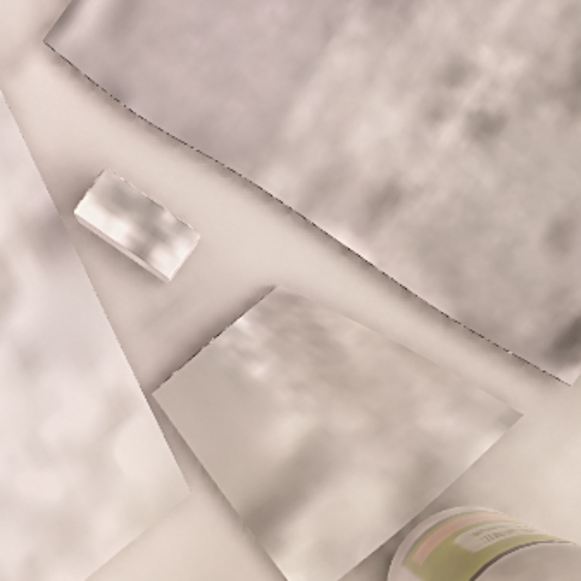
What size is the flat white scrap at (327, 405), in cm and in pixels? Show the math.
Actual span ≈ 10.8 cm
Edges: (248, 309), (417, 513)
Span in the image = √((417 - 248)² + (513 - 309)²) = 265 px
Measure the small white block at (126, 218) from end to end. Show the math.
Actual span ≈ 4.5 cm
Edges: (87, 191), (186, 260)
Span in the image = √((186 - 87)² + (260 - 191)²) = 121 px
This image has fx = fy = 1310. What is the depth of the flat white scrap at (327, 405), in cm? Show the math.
Distance from the camera = focal length · actual span / span in the image = 1310 · 10.8 / 265 = 53.4 cm
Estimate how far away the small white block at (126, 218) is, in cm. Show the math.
Distance from the camera = focal length · actual span / span in the image = 1310 · 4.5 / 121 = 48.7 cm
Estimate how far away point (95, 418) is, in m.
0.52
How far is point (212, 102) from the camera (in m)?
0.52
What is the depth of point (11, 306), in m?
0.52
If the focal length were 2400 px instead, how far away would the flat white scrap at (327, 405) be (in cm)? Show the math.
Distance from the camera = focal length · actual span / span in the image = 2400 · 10.8 / 265 = 97.8 cm
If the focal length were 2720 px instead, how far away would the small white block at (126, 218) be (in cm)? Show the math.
Distance from the camera = focal length · actual span / span in the image = 2720 · 4.5 / 121 = 101.2 cm
